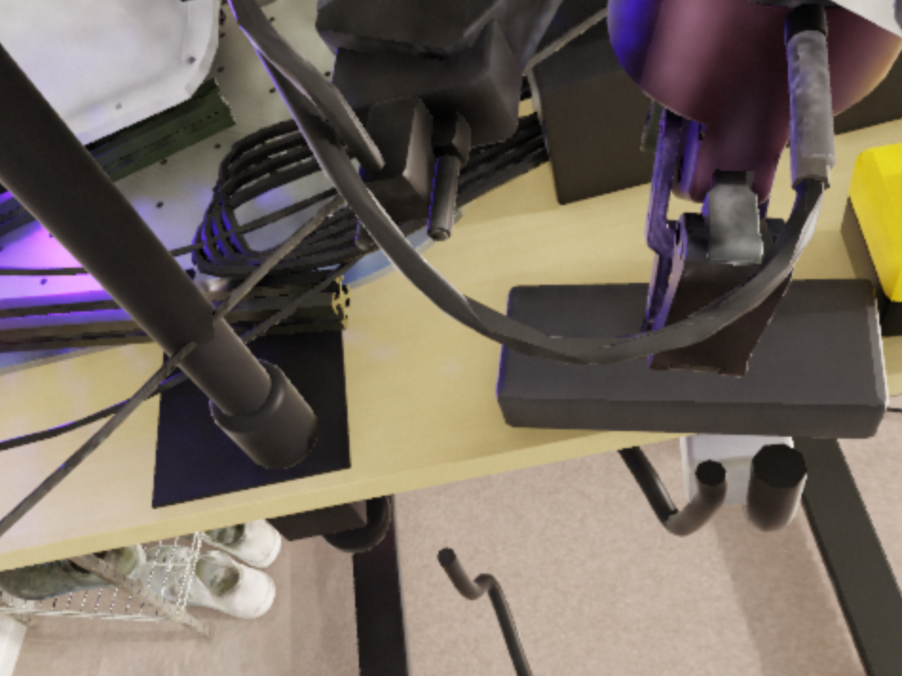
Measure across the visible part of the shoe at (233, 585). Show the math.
Real size ~ 9.3 cm
Opposite edges: (227, 613), (238, 564)
Size in pixels = sqrt((238 - 227)**2 + (613 - 564)**2) = 50 px
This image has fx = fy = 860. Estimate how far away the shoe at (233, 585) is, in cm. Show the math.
Depth = focal length * real size / size in pixels = 860 * 9.3 / 50 = 160.0 cm
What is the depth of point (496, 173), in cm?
45.0
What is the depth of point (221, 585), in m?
1.584
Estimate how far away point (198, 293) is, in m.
0.344
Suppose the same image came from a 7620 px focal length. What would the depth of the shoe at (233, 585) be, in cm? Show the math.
Depth = focal length * real size / size in pixels = 7620 * 9.3 / 50 = 1417.3 cm
